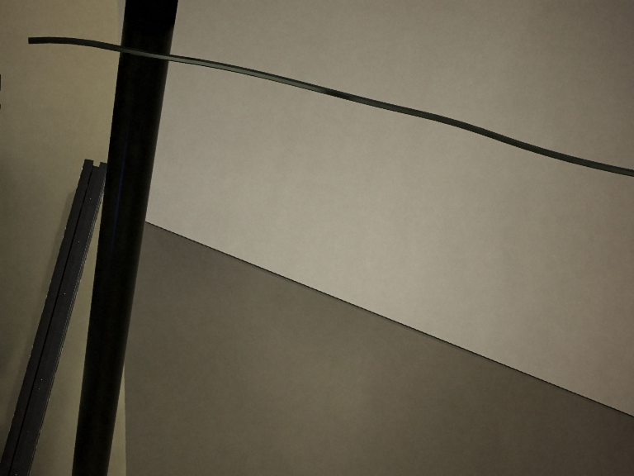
**Give me the depth of pixel (442, 197).
Options: 1.59 meters | 2.89 meters | 9.59 meters | 5.27 meters**
2.89 meters

**Report the depth value at pixel (404, 292).
Options: 4.35 meters | 2.75 meters | 6.88 meters**
2.75 meters

**Pixel (626, 396) vs pixel (111, 438): is the first one nearer the camera?
Options: Yes | No**
No

**What distance is pixel (612, 324) from the camera at?
Options: 2.79 meters | 1.88 meters**
2.79 meters

**What's the 3D distance pixel (394, 223) to pixel (442, 197)?
Options: 0.17 meters | 0.38 meters | 0.11 meters | 0.26 meters**
0.11 meters

**Say the depth of pixel (394, 223).
Options: 4.58 meters | 2.84 meters**
2.84 meters

**How far off is pixel (380, 472) from whoever took this picture?
Options: 4.36 meters | 7.51 meters | 2.53 meters | 12.95 meters**
2.53 meters

**Estimate the real-world distance between pixel (111, 438) and pixel (612, 324).
Options: 1.61 meters | 2.63 meters**
1.61 meters

